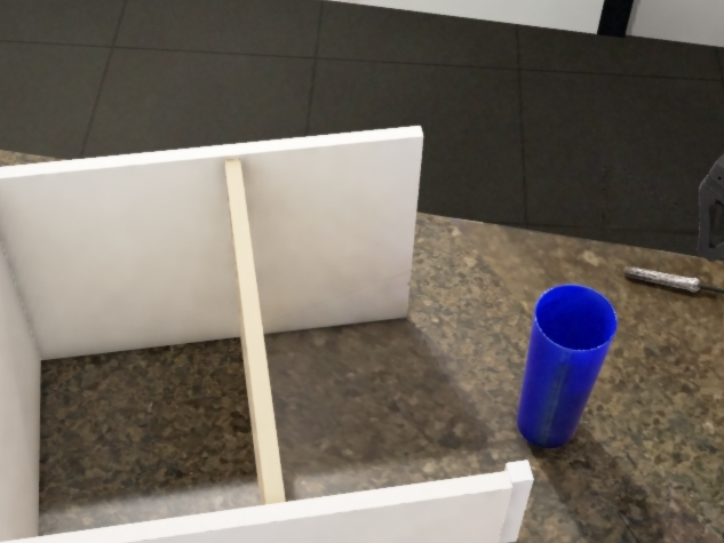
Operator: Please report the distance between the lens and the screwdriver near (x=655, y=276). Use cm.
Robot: 113.1
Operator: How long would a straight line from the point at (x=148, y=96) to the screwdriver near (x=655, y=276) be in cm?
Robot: 166.4
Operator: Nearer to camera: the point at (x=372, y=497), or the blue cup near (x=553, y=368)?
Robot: point at (x=372, y=497)
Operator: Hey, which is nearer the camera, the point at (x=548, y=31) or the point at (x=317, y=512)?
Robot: point at (x=317, y=512)
